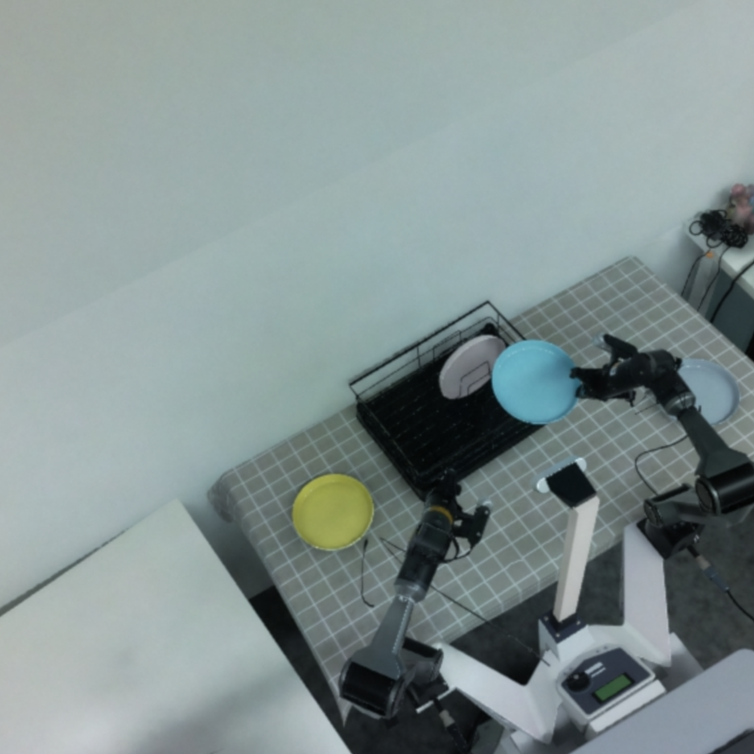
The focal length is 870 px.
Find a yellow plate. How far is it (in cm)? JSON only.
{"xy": [318, 519], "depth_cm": 197.2}
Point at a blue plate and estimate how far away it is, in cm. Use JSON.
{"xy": [544, 395], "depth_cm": 180.5}
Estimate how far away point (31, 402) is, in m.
1.599
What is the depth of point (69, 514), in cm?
190.9
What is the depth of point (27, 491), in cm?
178.2
